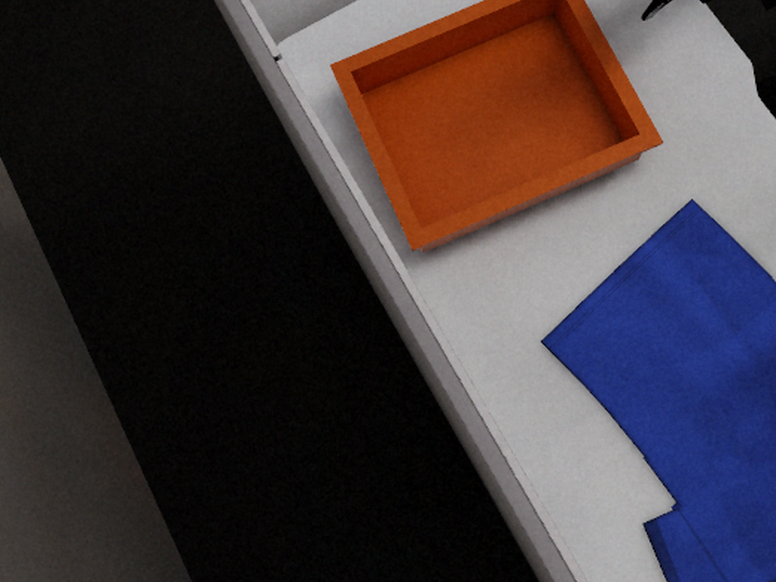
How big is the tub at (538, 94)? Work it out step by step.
Real size ≈ 35.2 cm
Opposite edges: (371, 160), (615, 55)
Size in the image = √((615 - 371)² + (160 - 55)²) = 266 px
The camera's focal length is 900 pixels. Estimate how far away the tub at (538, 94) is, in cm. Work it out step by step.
Distance = focal length × real size / size in the image = 900 × 35.2 / 266 = 119.1 cm
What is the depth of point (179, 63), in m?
2.148
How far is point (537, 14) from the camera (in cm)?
128.3
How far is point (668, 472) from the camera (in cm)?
111.4
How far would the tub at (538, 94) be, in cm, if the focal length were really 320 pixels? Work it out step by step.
Distance = focal length × real size / size in the image = 320 × 35.2 / 266 = 42.3 cm
